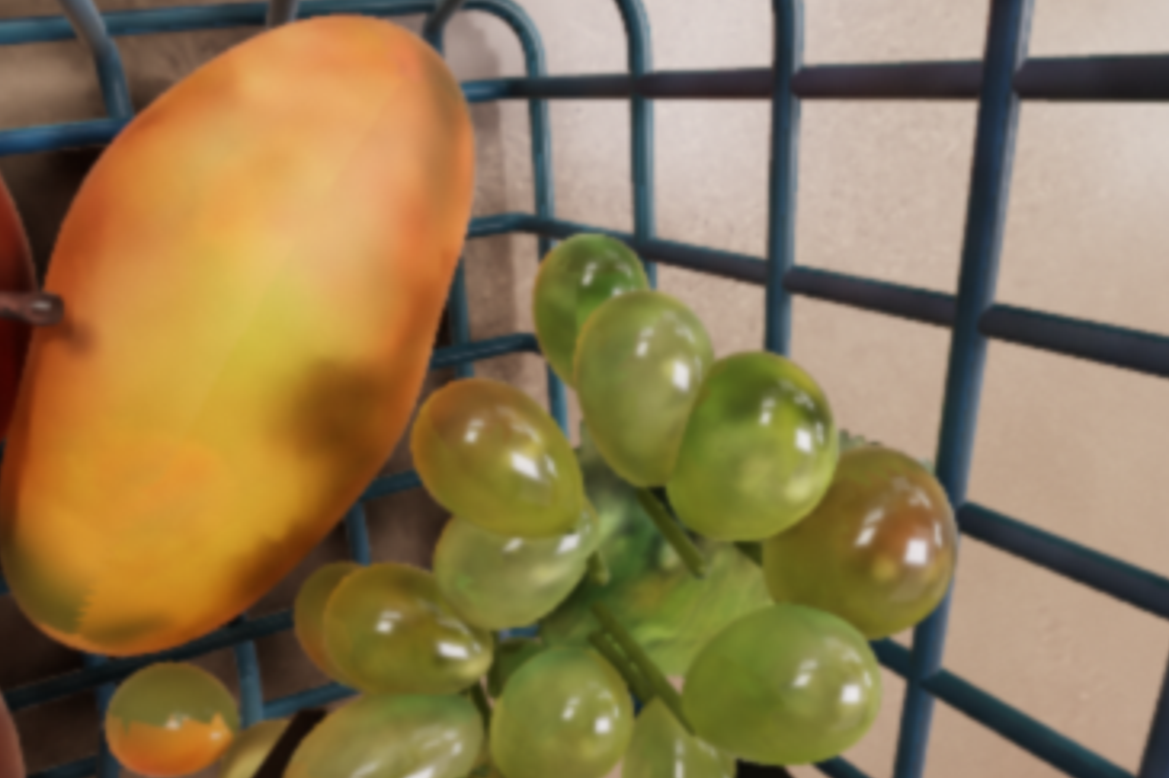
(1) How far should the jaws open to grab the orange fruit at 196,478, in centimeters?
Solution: A gripper closing on the orange fruit at 196,478 needs an opening of about 5.6 cm.
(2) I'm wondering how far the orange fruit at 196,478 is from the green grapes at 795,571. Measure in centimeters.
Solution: The real-world distance between the green grapes at 795,571 and the orange fruit at 196,478 is approximately 7.7 cm.
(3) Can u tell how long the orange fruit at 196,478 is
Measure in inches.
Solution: In the real world, the longest dimension of the orange fruit at 196,478 is about 3.8 in.
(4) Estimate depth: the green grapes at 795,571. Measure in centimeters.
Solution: The camera sees the green grapes at 795,571 at a depth of 9.0 cm.
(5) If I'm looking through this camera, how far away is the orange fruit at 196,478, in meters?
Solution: The z-distance from the camera to the orange fruit at 196,478 is 0.106 m.
